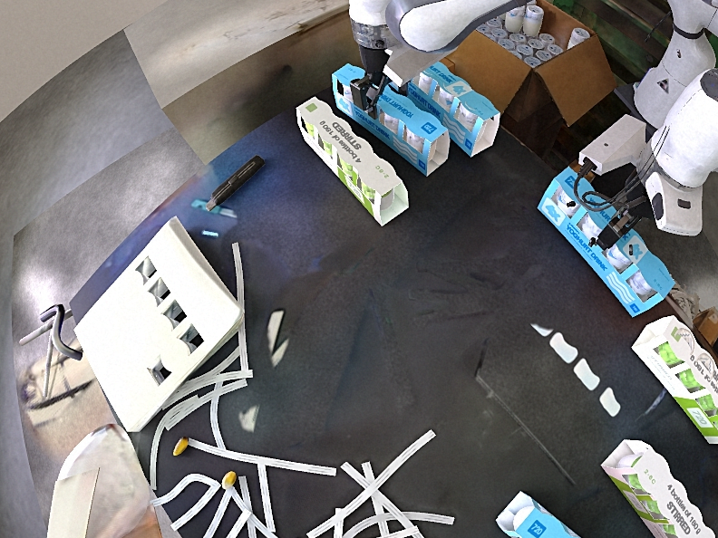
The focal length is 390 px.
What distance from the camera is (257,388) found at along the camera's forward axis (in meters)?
0.64

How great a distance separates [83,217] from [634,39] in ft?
8.53

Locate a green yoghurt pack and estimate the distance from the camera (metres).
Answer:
(678, 524), 0.367 metres

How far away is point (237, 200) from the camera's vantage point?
776 millimetres

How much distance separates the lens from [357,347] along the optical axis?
639mm

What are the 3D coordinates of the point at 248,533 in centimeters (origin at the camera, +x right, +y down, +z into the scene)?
(-18.7, 44.4, 54.4)

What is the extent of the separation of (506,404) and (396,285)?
0.27m

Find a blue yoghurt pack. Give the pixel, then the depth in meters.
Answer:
(511, 521), 0.498 meters

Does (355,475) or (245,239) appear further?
(245,239)

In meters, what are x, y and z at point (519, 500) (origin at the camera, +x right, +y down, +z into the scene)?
(0.254, 0.364, 0.513)

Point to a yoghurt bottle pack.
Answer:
(360, 175)

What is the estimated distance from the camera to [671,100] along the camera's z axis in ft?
2.05

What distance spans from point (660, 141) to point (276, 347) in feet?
2.12

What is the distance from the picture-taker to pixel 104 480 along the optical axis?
1.858 ft

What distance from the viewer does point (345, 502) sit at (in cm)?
55.1

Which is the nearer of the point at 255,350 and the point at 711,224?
the point at 255,350

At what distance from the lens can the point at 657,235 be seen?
55.14 inches

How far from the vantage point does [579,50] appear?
0.84 m

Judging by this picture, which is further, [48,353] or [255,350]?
[48,353]

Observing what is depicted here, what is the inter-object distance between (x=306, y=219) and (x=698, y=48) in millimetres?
884
